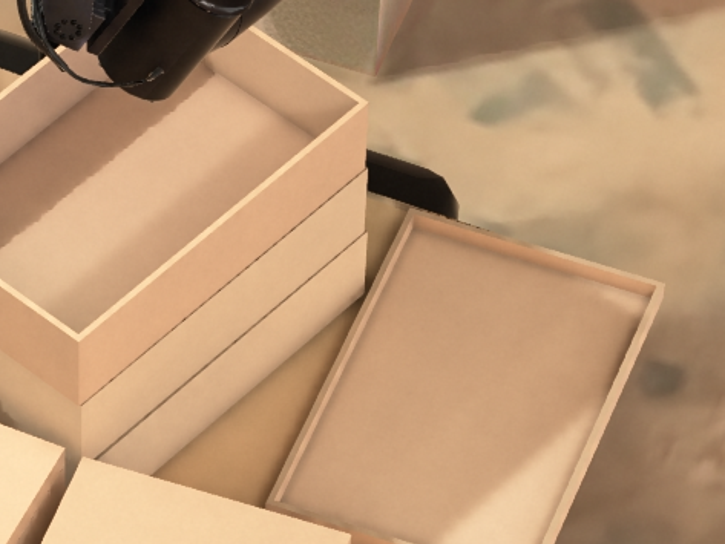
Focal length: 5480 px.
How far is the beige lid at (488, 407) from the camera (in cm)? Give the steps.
Actual size ≈ 24.0 cm
Edge pixels: (344, 343), (593, 453)
Size in pixels = sqrt((593 - 344)^2 + (453 - 343)^2) = 272 px
Depth = focal length * actual size / size in pixels = 5480 * 24.0 / 272 = 483.5 cm
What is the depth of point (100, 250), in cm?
456.4
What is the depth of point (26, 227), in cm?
458.2
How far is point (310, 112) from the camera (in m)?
4.619
